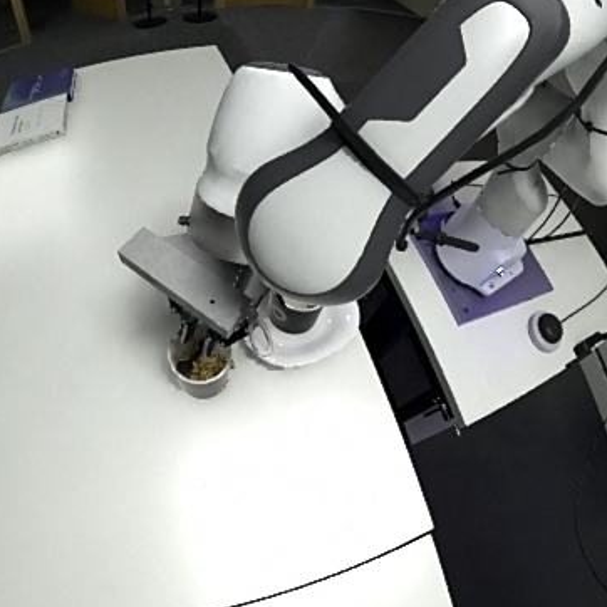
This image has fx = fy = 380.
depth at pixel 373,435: 585 millimetres
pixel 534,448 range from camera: 1405 millimetres
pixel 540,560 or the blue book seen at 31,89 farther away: Pixel 540,560
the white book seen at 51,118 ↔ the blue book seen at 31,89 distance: 253 millimetres
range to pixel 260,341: 603 millimetres
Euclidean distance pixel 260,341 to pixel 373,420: 223 millimetres
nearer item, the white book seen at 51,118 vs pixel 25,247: Pixel 25,247
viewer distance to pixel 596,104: 332 millimetres
